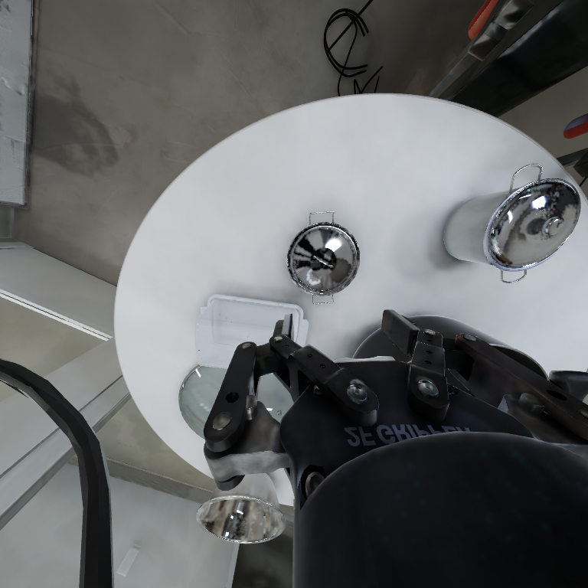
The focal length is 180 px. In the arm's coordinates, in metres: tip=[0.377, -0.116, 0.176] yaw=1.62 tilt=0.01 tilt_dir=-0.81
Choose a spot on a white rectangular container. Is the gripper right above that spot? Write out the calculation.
White rectangular container: pixel (303, 325)
Going straight down, the gripper lands at: (321, 286)
Gap right in the picture ≈ -0.029 m
Gap up in the picture ≈ -0.072 m
Picture right, in the arm's axes = (cos(yaw), sin(yaw)) = (cos(1.62), sin(1.62)) = (-0.049, 0.999)
Picture up, in the arm's axes = (-sin(yaw), cos(yaw)) = (-0.999, -0.049)
Move = gap right · picture right + gap up · picture up = -0.029 · (-0.049, 0.999) + (-0.072) · (-0.999, -0.049) = (0.073, -0.025) m
Goal = tip + move = (0.377, -0.116) + (0.073, -0.025) = (0.450, -0.141) m
Distance to move = √(0.073² + (-0.025)²) = 0.077 m
Lined up (within 0.02 m)? 0.077 ≥ 0.02, so no
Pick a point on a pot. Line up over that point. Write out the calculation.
Pot: pixel (465, 246)
Going straight down, the gripper lands at: (321, 286)
Gap right in the picture ≈ 0.188 m
Gap up in the picture ≈ 0.047 m
Picture right, in the arm's axes = (cos(yaw), sin(yaw)) = (cos(1.62), sin(1.62)) = (-0.049, 0.999)
Picture up, in the arm's axes = (-sin(yaw), cos(yaw)) = (-0.999, -0.049)
Move = gap right · picture right + gap up · picture up = 0.188 · (-0.049, 0.999) + 0.047 · (-0.999, -0.049) = (-0.056, 0.186) m
Goal = tip + move = (0.377, -0.116) + (-0.056, 0.186) = (0.321, 0.070) m
Distance to move = √((-0.056)² + 0.186²) = 0.194 m
Already lined up (within 0.02 m)? 0.194 ≥ 0.02, so no
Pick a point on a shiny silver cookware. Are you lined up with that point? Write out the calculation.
Shiny silver cookware: pixel (522, 223)
Going straight down, the gripper lands at: (321, 286)
Gap right in the picture ≈ 0.209 m
Gap up in the picture ≈ 0.073 m
Picture right, in the arm's axes = (cos(yaw), sin(yaw)) = (cos(1.62), sin(1.62)) = (-0.049, 0.999)
Picture up, in the arm's axes = (-sin(yaw), cos(yaw)) = (-0.999, -0.049)
Move = gap right · picture right + gap up · picture up = 0.209 · (-0.049, 0.999) + 0.073 · (-0.999, -0.049) = (-0.083, 0.205) m
Goal = tip + move = (0.377, -0.116) + (-0.083, 0.205) = (0.294, 0.089) m
Distance to move = √((-0.083)² + 0.205²) = 0.221 m
Lined up (within 0.02 m)? 0.221 ≥ 0.02, so no
